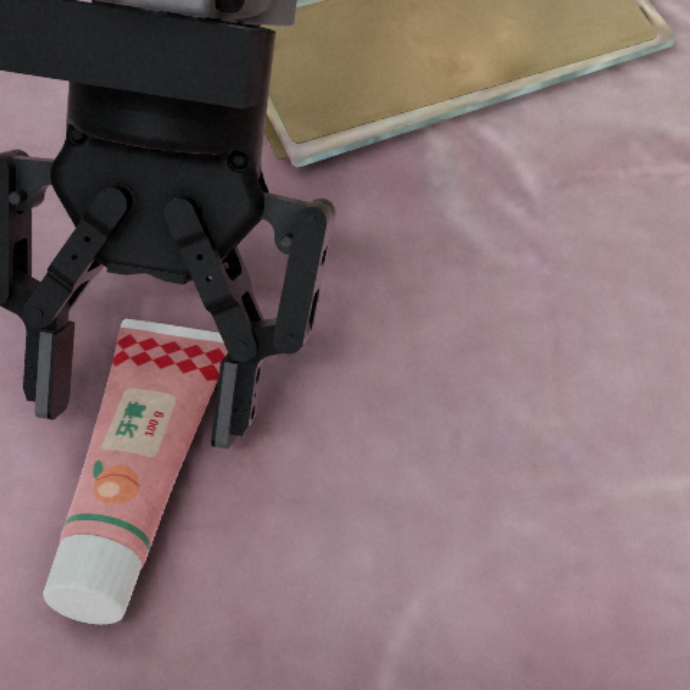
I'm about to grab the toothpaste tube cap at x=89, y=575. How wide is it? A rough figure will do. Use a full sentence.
The physical width of the toothpaste tube cap at x=89, y=575 comes out to 0.03 m.
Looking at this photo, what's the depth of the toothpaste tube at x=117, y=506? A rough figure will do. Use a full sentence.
The estimated depth of the toothpaste tube at x=117, y=506 from the camera is 0.49 m.
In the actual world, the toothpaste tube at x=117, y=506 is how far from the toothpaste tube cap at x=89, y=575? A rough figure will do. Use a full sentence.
The toothpaste tube cap at x=89, y=575 lies at a distance from the toothpaste tube at x=117, y=506 of about 0.03 m.
